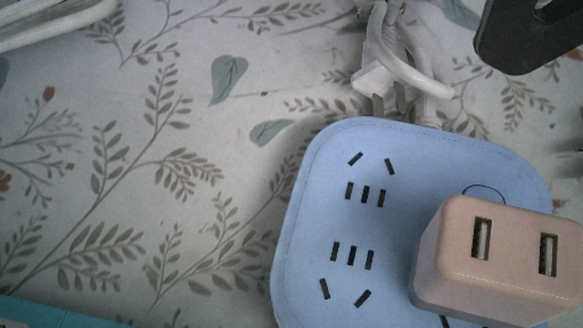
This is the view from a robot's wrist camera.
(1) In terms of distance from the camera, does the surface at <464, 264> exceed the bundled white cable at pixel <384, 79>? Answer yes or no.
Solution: No.
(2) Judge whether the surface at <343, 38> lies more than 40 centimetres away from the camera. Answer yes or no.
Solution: No.
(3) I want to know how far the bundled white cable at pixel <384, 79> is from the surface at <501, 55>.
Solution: 9.8 centimetres.
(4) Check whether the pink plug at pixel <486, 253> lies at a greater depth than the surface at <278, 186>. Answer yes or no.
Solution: No.
